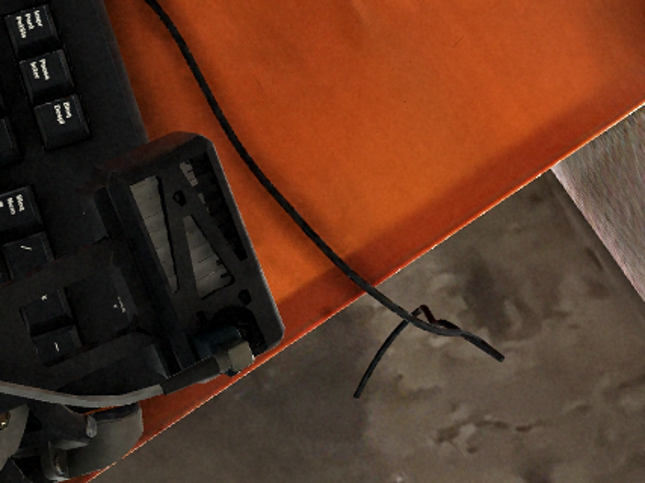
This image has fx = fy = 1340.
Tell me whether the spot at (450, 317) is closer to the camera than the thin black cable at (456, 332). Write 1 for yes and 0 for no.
0
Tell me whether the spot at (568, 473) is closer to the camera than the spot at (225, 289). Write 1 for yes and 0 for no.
0
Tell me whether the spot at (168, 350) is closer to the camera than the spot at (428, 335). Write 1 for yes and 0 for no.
1
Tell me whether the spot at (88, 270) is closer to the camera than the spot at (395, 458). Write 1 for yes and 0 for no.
1
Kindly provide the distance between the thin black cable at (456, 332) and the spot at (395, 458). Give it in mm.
717mm
